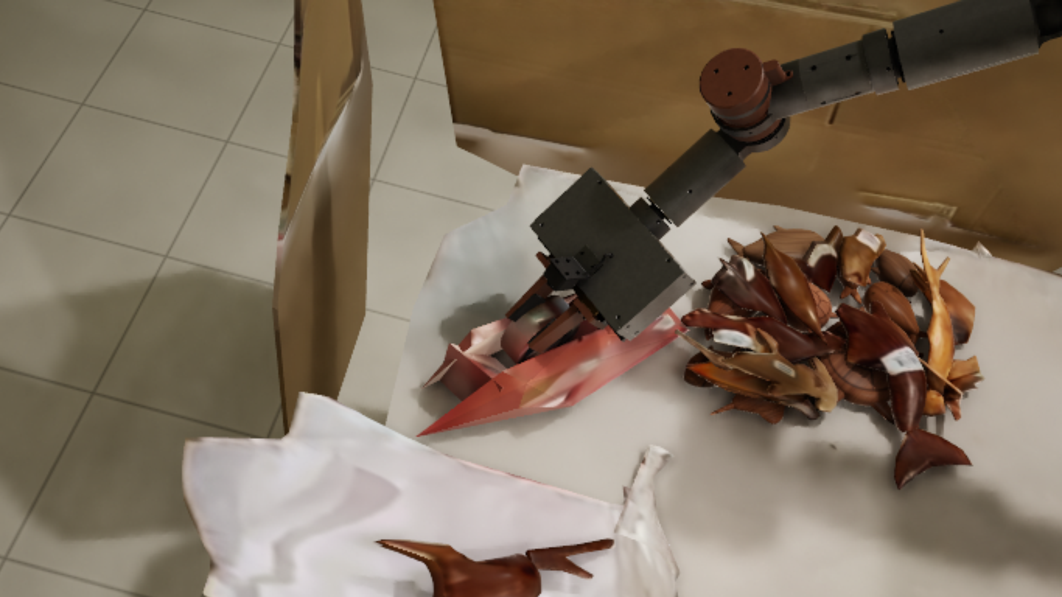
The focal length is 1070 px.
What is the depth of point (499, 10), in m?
1.170
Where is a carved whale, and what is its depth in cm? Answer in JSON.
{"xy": [907, 375], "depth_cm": 110.6}
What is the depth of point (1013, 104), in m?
1.143
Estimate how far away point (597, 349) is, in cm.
108.8
